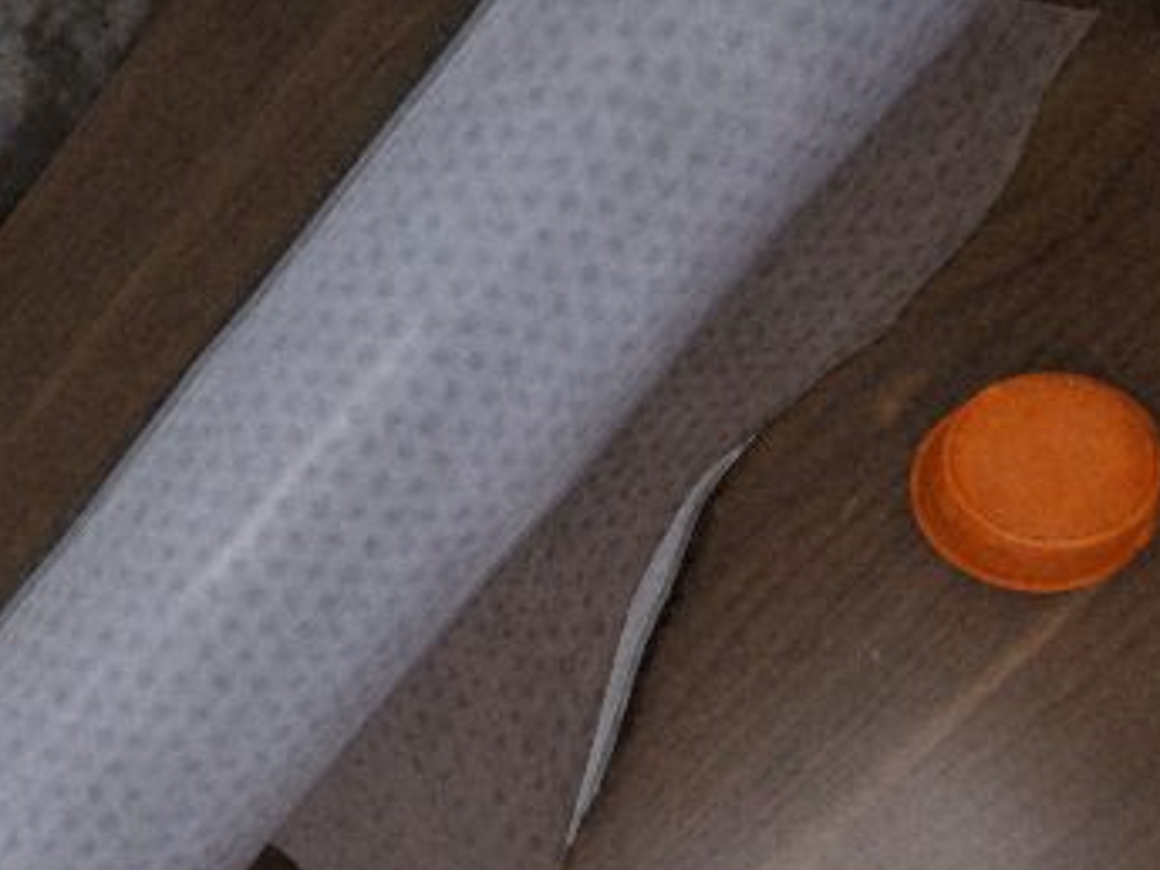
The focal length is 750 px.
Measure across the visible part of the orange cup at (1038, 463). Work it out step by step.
Physical size ≈ 6.3 cm
Endpoints: (1038, 374), (1038, 593)
Size in pixels = 593 - 374 = 219 px
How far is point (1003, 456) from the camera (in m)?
0.20
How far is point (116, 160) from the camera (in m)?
0.50
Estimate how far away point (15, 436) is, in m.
0.47
